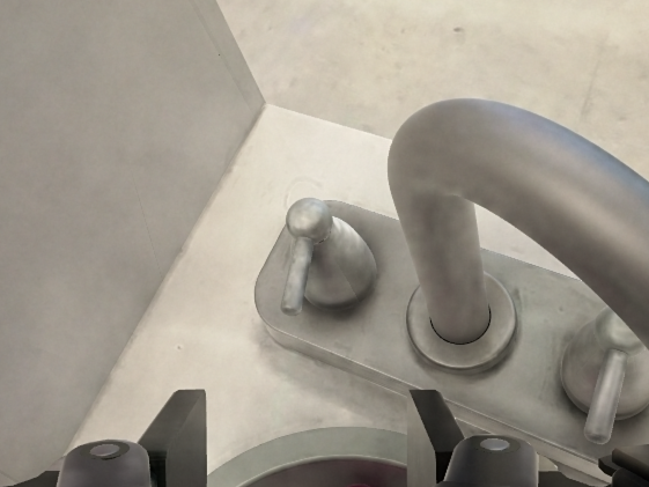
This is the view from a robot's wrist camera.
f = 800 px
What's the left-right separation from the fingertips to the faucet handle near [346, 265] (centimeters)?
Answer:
right: 1.0 cm
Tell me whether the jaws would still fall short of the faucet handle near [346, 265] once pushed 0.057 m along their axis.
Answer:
yes
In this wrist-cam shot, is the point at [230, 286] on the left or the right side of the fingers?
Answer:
left
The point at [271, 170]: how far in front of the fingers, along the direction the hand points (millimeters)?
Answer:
188 mm
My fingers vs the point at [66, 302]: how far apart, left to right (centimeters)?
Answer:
left: 8.7 cm
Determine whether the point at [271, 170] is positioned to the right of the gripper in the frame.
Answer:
no
